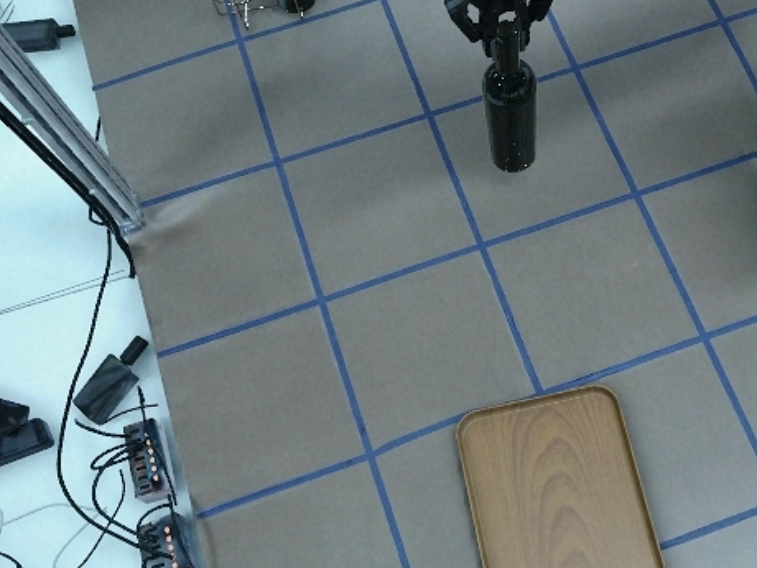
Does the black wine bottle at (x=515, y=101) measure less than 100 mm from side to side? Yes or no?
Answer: yes
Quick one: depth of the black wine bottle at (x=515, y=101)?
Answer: roughly 1101 mm
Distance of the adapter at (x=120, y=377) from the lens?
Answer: roughly 1269 mm
